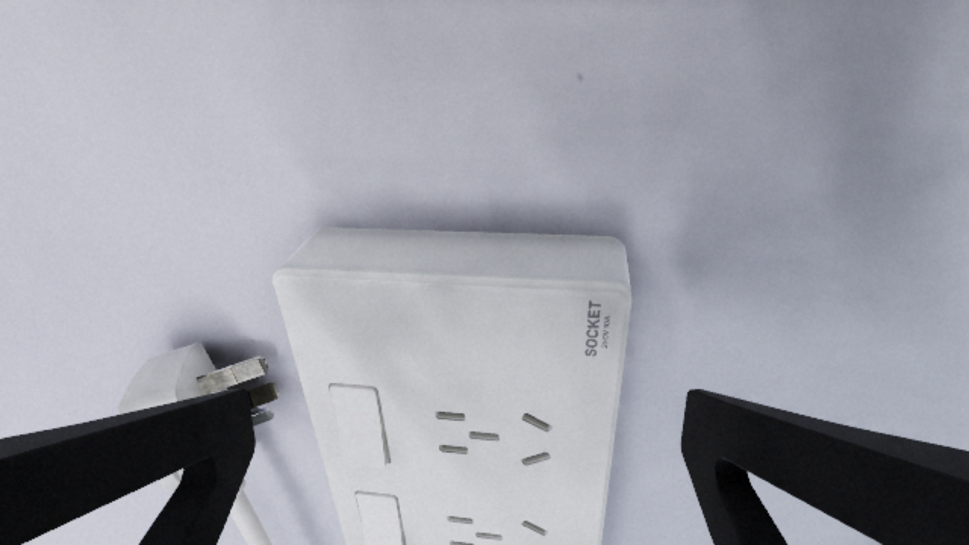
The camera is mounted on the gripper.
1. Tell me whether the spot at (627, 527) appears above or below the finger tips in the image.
Below
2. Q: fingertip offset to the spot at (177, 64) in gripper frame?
0.073 m left, 0.072 m up, 0.045 m forward
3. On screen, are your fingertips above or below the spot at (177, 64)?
Below
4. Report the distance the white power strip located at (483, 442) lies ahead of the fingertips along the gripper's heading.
About 0.028 m
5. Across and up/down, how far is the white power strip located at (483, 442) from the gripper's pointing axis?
0.003 m right, 0.026 m down
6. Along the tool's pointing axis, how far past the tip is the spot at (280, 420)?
About 0.071 m
